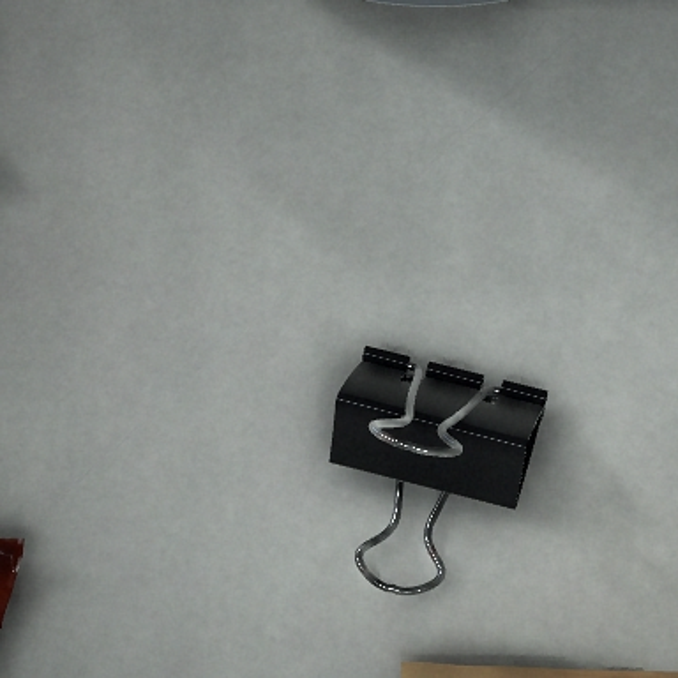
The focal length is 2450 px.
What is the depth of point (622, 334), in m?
0.43
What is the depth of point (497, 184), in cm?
44.8
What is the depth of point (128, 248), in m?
0.44
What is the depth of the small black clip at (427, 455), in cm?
44.0
